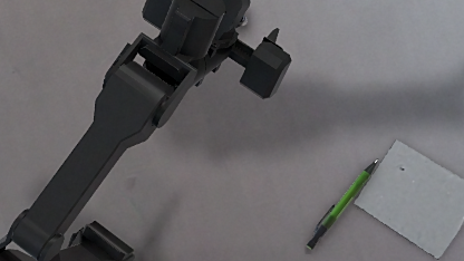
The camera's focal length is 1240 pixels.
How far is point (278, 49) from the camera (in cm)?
144.1
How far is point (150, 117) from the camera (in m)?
1.315
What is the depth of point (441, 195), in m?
1.672
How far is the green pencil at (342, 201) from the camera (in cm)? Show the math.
True span ≈ 15.5 cm
Edge pixels: (307, 246), (377, 158)
Span in pixels = √((377 - 307)² + (246 - 158)²) = 112 px
Distance = focal length · true span / span in pixels = 1240 · 15.5 / 112 = 171.6 cm
